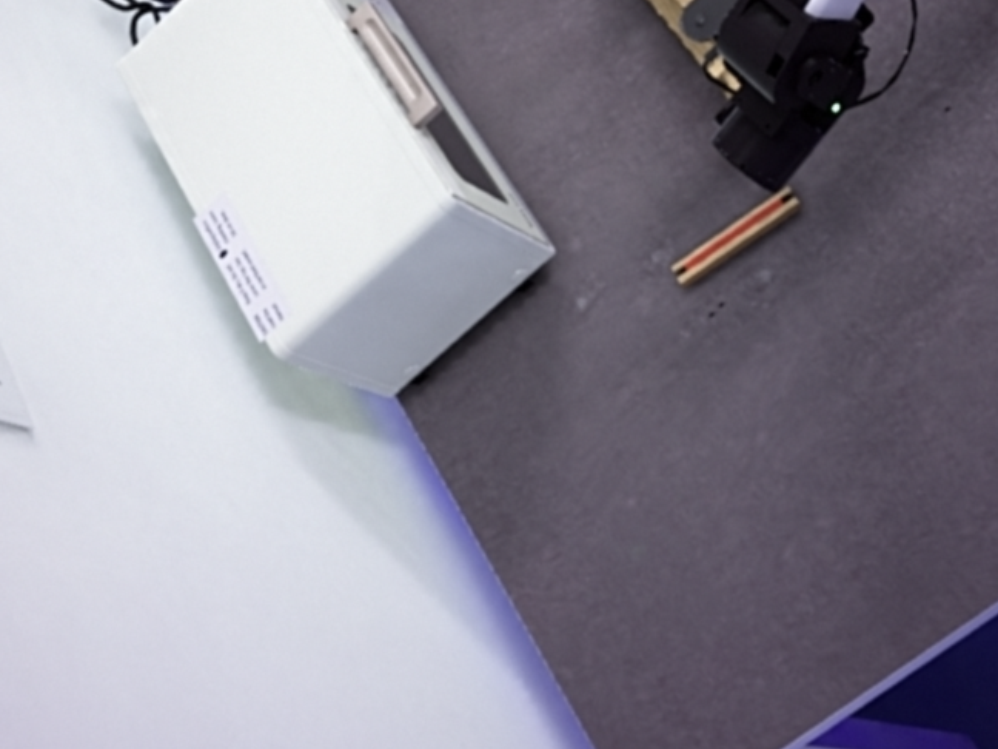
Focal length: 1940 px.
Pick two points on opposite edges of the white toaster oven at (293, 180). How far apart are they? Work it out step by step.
Real size ≈ 26.0 cm
Endpoints: (203, 237), (445, 86)
Apparent size = √((445 − 203)² + (237 − 86)²) = 285 px
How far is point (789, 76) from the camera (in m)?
1.281
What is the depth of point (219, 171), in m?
1.654
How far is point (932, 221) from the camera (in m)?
1.532
